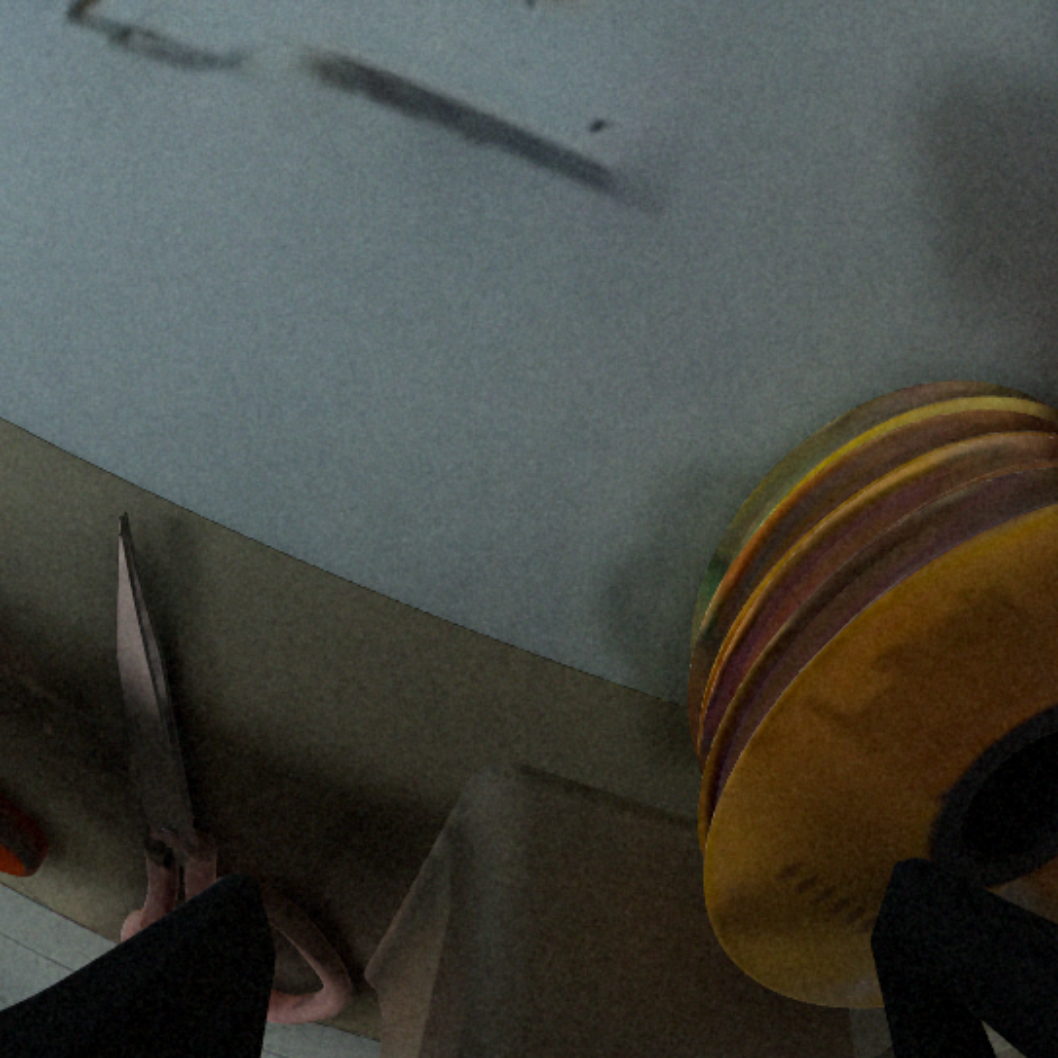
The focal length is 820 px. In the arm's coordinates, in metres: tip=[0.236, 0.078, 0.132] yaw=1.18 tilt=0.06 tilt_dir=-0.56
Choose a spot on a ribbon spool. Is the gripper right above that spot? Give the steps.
Ribbon spool: at (838, 704)
Going straight down, the gripper lands at: (560, 544)
Error right in the picture ~ 0.040 m
Error up in the picture ~ 0.002 m
Picture right, in the arm's axes = (cos(yaw), sin(yaw)) = (cos(1.18), sin(1.18)) = (0.381, 0.925)
Picture up, in the arm's axes = (-sin(yaw), cos(yaw)) = (-0.925, 0.381)
Move = error right * picture right + error up * picture up = 0.040 * (0.381, 0.925) + 0.002 * (-0.925, 0.381) = (0.013, 0.038) m
New position = tip + move = (0.236, 0.078) + (0.013, 0.038) = (0.249, 0.116) m
Length of the move = sqrt(0.013**2 + 0.038**2) = 0.040 m
Lined up (within 0.02 m)? 0.040 >= 0.02, so no
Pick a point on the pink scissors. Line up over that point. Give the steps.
Pink scissors: at (145, 698)
Going straight down, the gripper lands at: (560, 544)
Error right in the picture ~ -0.101 m
Error up in the picture ~ -0.041 m
Picture right, in the arm's axes = (cos(yaw), sin(yaw)) = (cos(1.18), sin(1.18)) = (0.381, 0.925)
Picture up, in the arm's axes = (-sin(yaw), cos(yaw)) = (-0.925, 0.381)
Move = error right * picture right + error up * picture up = -0.101 * (0.381, 0.925) + (-0.041) * (-0.925, 0.381) = (-0.001, -0.109) m
New position = tip + move = (0.236, 0.078) + (-0.001, -0.109) = (0.235, -0.031) m
Length of the move = sqrt((-0.001)**2 + (-0.109)**2) = 0.109 m
Lined up already (within 0.02 m)? 0.109 >= 0.02, so no
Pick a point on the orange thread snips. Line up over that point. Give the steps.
Orange thread snips: at (8, 827)
Going straight down, the gripper lands at: (560, 544)
Error right in the picture ~ -0.164 m
Error up in the picture ~ -0.097 m
Picture right, in the arm's axes = (cos(yaw), sin(yaw)) = (cos(1.18), sin(1.18)) = (0.381, 0.925)
Picture up, in the arm's axes = (-sin(yaw), cos(yaw)) = (-0.925, 0.381)
Move = error right * picture right + error up * picture up = -0.164 * (0.381, 0.925) + (-0.097) * (-0.925, 0.381) = (0.027, -0.189) m
New position = tip + move = (0.236, 0.078) + (0.027, -0.189) = (0.263, -0.111) m
Length of the move = sqrt(0.027**2 + (-0.189)**2) = 0.191 m
Lined up already (within 0.02 m)? 0.191 >= 0.02, so no
